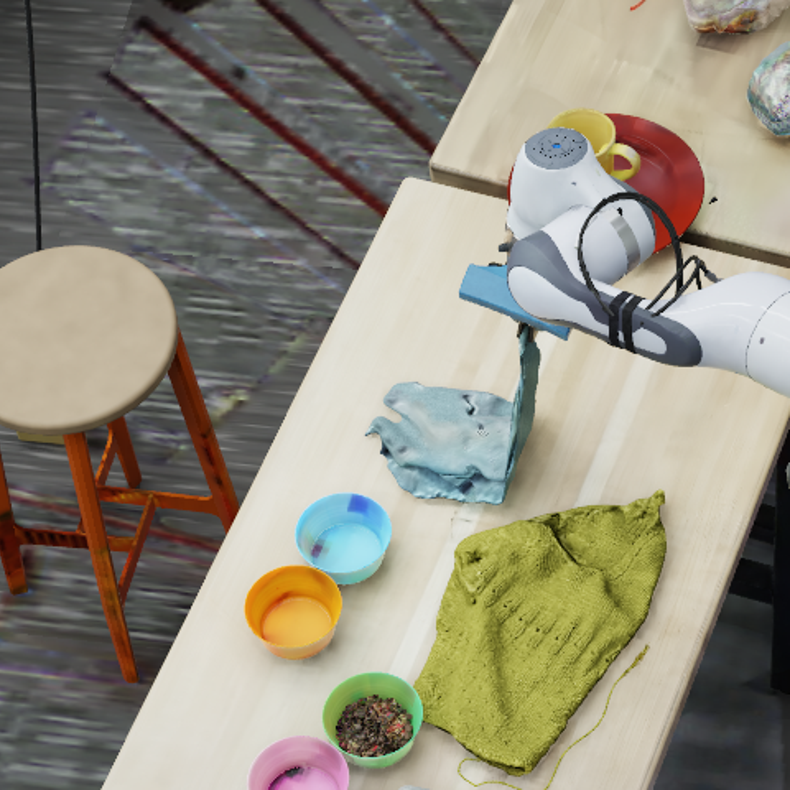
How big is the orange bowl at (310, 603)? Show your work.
Physical span ≈ 11.6 cm
Edge pixels: (276, 655), (306, 566)
Apparent span = √((306 − 276)² + (655 − 566)²) = 94 px
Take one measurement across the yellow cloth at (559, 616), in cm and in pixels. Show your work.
Physical span ≈ 24.4 cm
Edge pixels: (456, 547), (618, 656)
Apparent span = √((618 − 456)² + (656 − 547)²) = 195 px
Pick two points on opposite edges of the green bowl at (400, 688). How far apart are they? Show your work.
Physical span ≈ 11.6 cm
Edge pixels: (339, 683), (408, 751)
Apparent span = √((408 − 339)² + (751 − 683)²) = 97 px
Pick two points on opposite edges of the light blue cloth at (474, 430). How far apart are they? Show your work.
Physical span ≈ 20.3 cm
Edge pixels: (388, 470), (534, 404)
Apparent span = √((534 − 388)² + (470 − 404)²) = 160 px
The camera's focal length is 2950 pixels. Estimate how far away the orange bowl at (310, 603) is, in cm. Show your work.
Distance from the camera = focal length × physical span / apparent span = 2950 × 11.6 / 94 = 364.0 cm
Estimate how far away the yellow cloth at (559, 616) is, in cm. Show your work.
Distance from the camera = focal length × physical span / apparent span = 2950 × 24.4 / 195 = 369.1 cm
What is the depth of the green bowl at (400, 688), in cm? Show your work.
Distance from the camera = focal length × physical span / apparent span = 2950 × 11.6 / 97 = 352.8 cm
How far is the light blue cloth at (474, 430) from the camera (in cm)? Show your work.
Distance from the camera = focal length × physical span / apparent span = 2950 × 20.3 / 160 = 374.3 cm
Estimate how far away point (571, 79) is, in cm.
406.1
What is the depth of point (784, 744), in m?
4.471
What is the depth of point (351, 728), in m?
3.453
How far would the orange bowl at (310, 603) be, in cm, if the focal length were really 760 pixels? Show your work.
Distance from the camera = focal length × physical span / apparent span = 760 × 11.6 / 94 = 93.8 cm
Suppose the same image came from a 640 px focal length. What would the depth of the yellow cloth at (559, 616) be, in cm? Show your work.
Distance from the camera = focal length × physical span / apparent span = 640 × 24.4 / 195 = 80.1 cm
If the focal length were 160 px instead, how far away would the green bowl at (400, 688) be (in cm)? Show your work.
Distance from the camera = focal length × physical span / apparent span = 160 × 11.6 / 97 = 19.1 cm
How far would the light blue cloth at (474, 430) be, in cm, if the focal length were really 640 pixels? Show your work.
Distance from the camera = focal length × physical span / apparent span = 640 × 20.3 / 160 = 81.2 cm
